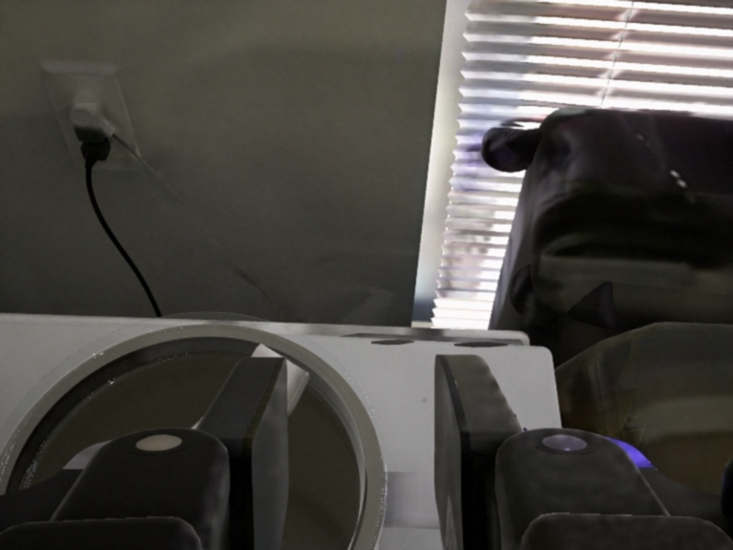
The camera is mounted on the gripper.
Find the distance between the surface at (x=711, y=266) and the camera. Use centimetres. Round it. Around 60 cm.
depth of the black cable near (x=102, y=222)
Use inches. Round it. Around 30 in.
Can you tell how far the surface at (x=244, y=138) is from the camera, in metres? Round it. Around 0.75 m.
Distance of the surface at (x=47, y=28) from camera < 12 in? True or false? False.
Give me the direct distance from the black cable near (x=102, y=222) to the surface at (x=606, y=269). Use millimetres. Around 486 mm.
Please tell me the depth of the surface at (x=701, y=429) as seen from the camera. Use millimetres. Around 346 mm.
